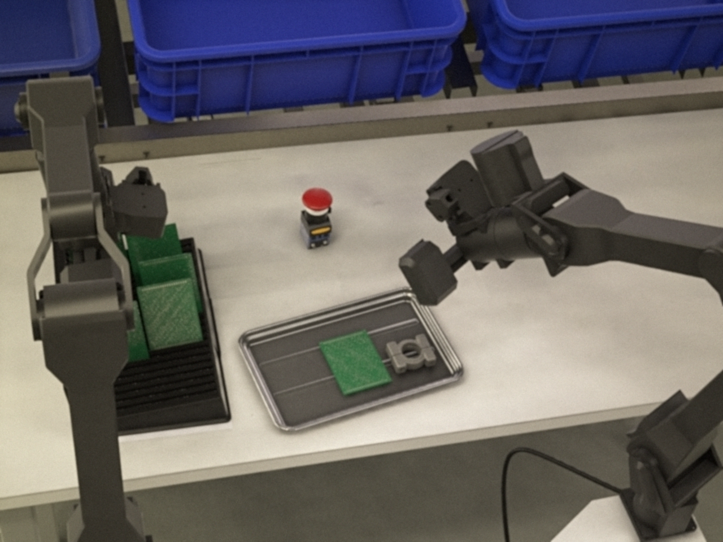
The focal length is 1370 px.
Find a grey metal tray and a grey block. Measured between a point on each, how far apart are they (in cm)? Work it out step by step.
Grey metal tray: at (293, 346), depth ~ 159.9 cm
Grey block: at (392, 350), depth ~ 158.8 cm
Difference in the image plane ~ 11.6 cm
Depth difference = 159.9 - 158.8 = 1.1 cm
Straight-line distance = sqrt(difference in the image plane**2 + depth difference**2) = sqrt(11.6**2 + 1.1**2) = 11.7 cm
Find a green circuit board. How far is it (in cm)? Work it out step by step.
Position in the image: (164, 333)
Edge pixels: (143, 319), (196, 308)
Size in pixels = sqrt((196 - 143)**2 + (319 - 308)**2) = 54 px
Physical size ~ 6.0 cm
Depth = focal length * physical size / size in pixels = 1370 * 6.0 / 54 = 152.2 cm
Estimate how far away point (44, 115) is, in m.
1.242
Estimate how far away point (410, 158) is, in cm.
182.7
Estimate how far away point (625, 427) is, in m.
2.627
